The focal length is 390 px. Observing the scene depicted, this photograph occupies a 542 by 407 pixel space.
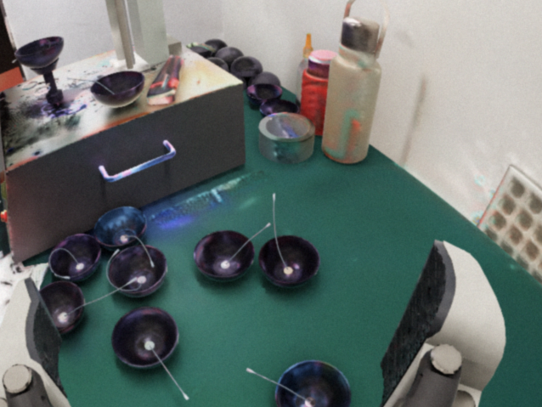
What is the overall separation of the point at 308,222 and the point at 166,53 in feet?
1.22

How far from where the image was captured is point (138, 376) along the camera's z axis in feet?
1.30

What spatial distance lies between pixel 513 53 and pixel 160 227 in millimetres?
569

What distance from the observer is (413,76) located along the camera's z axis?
61.5cm

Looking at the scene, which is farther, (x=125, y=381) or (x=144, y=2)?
(x=144, y=2)

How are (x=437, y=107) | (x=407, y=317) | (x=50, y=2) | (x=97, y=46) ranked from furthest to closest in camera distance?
(x=97, y=46), (x=50, y=2), (x=437, y=107), (x=407, y=317)

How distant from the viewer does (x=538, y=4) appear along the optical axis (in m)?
0.38

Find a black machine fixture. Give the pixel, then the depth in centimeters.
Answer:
(52, 97), 52.6 centimeters

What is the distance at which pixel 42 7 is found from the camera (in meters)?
0.74

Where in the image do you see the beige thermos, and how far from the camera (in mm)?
(352, 98), 596 mm

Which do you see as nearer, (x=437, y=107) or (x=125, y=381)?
(x=125, y=381)

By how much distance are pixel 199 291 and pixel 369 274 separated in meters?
0.23

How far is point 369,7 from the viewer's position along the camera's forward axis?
62.3 cm

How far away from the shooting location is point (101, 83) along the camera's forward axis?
1.688 feet

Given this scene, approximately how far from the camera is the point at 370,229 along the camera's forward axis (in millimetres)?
573

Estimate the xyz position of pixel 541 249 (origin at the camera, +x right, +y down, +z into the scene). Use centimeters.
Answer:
(41.3, 6.1, 49.7)

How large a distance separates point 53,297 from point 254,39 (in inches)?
31.43

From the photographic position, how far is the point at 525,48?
16.72 inches

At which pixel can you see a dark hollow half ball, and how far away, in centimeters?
(130,84), 53.2 centimeters

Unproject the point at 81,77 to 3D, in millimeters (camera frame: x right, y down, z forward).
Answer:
(-322, -223, 599)
